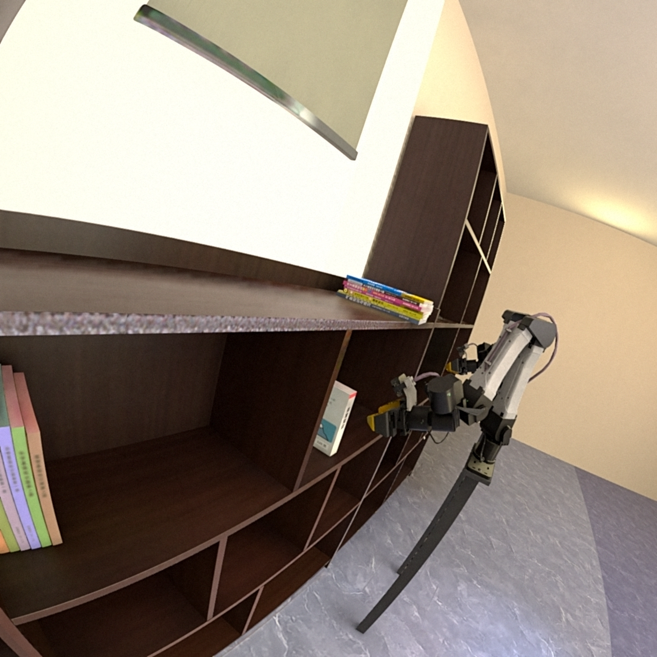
Measured from the camera, the closer of the lavender book at pixel [6, 455] and the surface at [252, 366] is the lavender book at pixel [6, 455].
Measured from the camera, the closer of the surface at [116, 592] and the surface at [13, 361] is the surface at [13, 361].
Measured from the camera, the closer of the surface at [129, 553] and the surface at [274, 33] is the surface at [129, 553].
Measured from the camera, the closer of the surface at [99, 453] and the surface at [412, 576] is the surface at [99, 453].
The distance of the surface at [412, 576] from the lavender book at pixel [6, 455] is about 113 cm.
The surface at [252, 366] and the surface at [13, 361] are 47 cm apart.
